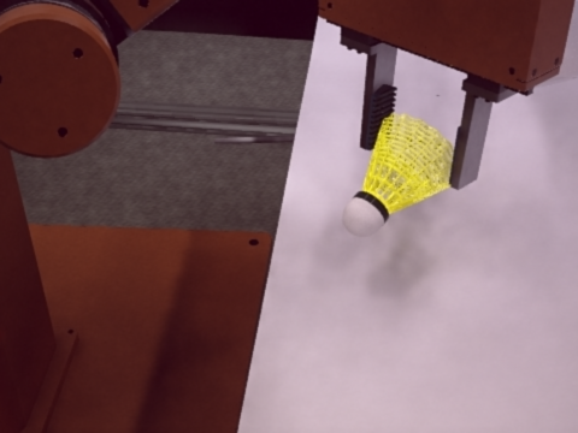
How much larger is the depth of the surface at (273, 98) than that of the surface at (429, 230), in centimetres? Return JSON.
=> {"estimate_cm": 131.5}
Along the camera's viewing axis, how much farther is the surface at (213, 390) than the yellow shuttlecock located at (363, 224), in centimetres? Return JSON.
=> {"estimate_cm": 45.1}
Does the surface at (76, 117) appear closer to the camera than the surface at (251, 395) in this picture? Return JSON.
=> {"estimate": true}
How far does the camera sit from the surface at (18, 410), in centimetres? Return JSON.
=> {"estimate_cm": 107.2}
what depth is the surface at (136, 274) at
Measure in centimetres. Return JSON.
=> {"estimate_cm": 128.7}
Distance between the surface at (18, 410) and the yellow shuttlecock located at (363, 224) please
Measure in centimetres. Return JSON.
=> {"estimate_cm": 53.2}
